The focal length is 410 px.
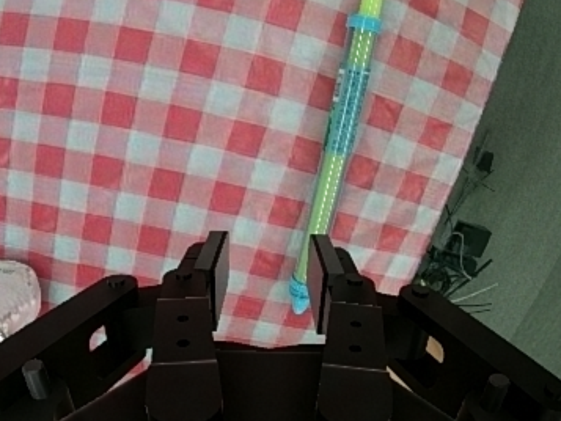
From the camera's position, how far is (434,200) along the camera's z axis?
0.42 meters

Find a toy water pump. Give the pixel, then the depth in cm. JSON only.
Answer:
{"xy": [335, 159], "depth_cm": 36.3}

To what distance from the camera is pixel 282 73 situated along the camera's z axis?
1.174ft

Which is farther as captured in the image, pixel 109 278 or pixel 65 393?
pixel 109 278

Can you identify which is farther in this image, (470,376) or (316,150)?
(316,150)

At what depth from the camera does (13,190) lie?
36.2cm

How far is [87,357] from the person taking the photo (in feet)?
0.29

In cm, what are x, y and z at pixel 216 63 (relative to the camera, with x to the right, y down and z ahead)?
(-5.6, -13.1, 34.7)

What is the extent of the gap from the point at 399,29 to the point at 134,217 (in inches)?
12.34

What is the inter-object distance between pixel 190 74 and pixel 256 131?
0.08 meters

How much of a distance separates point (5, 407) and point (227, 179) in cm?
33.3

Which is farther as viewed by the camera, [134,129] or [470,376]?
[134,129]

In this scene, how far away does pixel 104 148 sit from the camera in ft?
1.19

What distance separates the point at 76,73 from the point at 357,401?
0.37m

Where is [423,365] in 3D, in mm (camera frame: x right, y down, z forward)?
(41, 43, 107)

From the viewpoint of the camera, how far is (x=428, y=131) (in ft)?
1.29

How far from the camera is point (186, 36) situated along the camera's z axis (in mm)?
334

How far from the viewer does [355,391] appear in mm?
60
